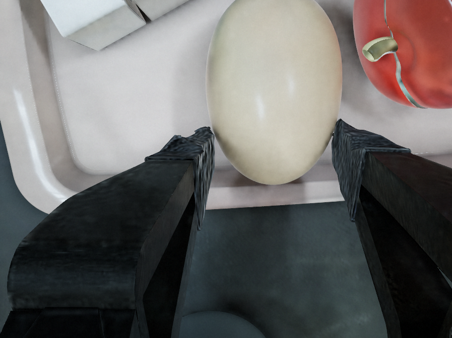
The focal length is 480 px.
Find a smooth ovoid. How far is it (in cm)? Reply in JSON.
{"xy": [265, 135], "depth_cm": 13.3}
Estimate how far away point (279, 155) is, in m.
0.135
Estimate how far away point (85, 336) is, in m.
0.071
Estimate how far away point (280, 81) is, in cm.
13.0
